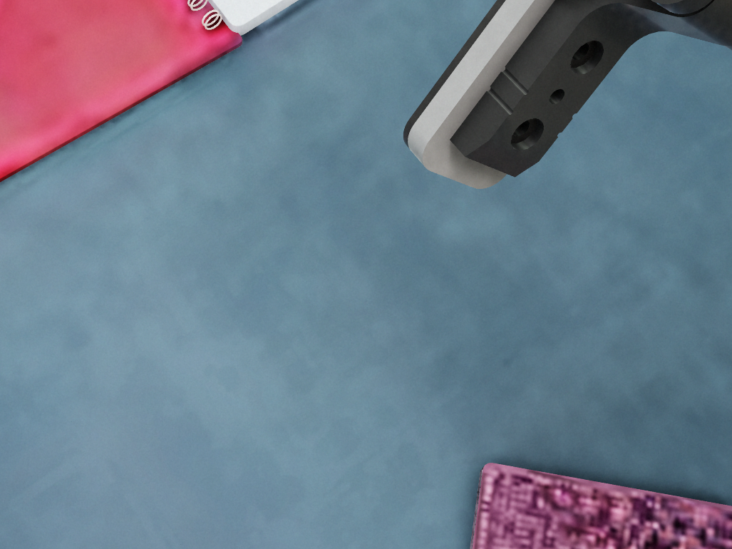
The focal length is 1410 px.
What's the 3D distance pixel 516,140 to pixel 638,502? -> 0.274 meters
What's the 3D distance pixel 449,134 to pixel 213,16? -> 0.316 meters
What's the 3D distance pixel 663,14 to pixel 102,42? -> 0.359 meters
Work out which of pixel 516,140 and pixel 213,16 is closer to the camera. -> pixel 516,140
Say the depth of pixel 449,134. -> 0.237 meters
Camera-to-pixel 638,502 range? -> 0.485 meters
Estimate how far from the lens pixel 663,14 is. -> 0.215 meters
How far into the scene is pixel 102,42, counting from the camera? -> 0.539 meters
